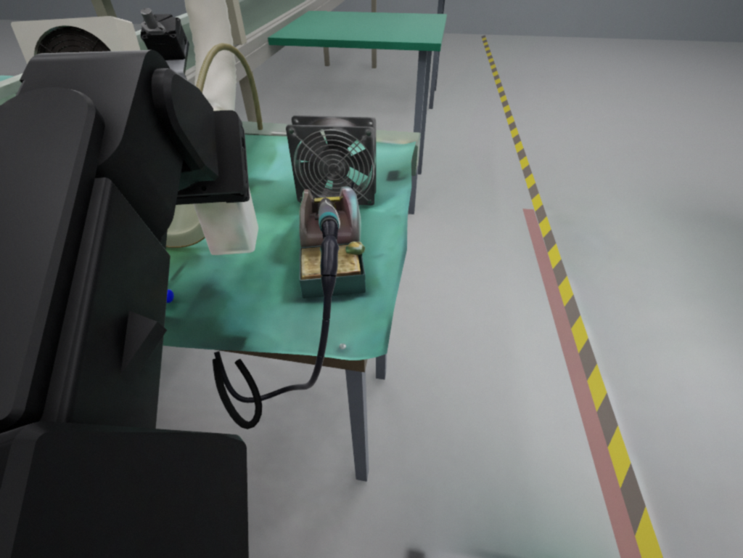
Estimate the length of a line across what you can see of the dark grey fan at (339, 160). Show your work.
Physical size ~ 12.7 cm
Endpoints: (291, 160), (376, 160)
Size in pixels = 376 - 291 = 85 px
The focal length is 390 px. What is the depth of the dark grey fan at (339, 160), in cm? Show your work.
Distance from the camera = focal length * physical size / size in pixels = 390 * 12.7 / 85 = 58.3 cm
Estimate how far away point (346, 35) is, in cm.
145.7
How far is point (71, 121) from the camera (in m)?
0.165
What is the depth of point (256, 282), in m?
0.497
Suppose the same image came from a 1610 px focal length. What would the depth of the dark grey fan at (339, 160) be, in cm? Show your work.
Distance from the camera = focal length * physical size / size in pixels = 1610 * 12.7 / 85 = 240.6 cm
